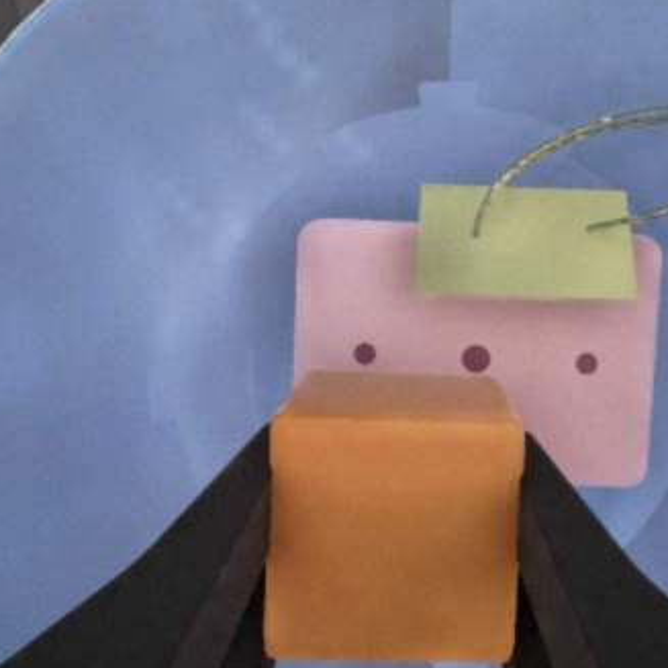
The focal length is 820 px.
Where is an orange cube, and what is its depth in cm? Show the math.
Position in the image: (352, 523)
Edges: (390, 661), (399, 373)
Apparent size = √((399 - 390)² + (661 - 373)²) = 288 px
Actual size ≈ 3.4 cm
Depth = focal length · actual size / apparent size = 820 · 3.4 / 288 = 9.7 cm
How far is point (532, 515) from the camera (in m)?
0.082
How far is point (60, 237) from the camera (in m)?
0.123
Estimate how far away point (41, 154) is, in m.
0.111
